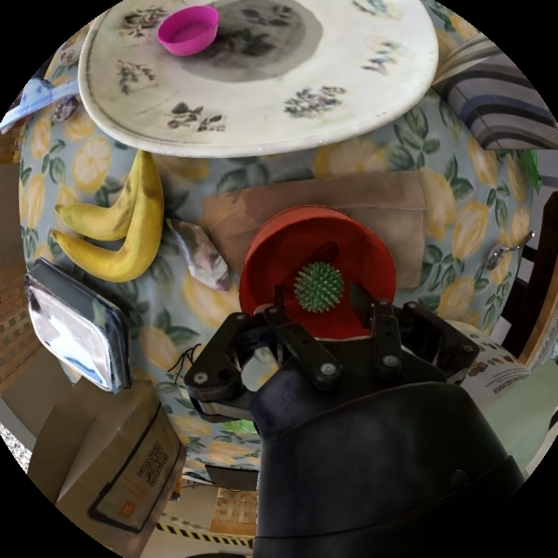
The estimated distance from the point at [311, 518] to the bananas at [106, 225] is twenty-four centimetres.
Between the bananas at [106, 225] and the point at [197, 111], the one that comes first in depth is the point at [197, 111].
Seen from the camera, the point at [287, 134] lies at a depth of thirteen centimetres.
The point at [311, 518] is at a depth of two centimetres.
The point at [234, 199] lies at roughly nineteen centimetres from the camera.
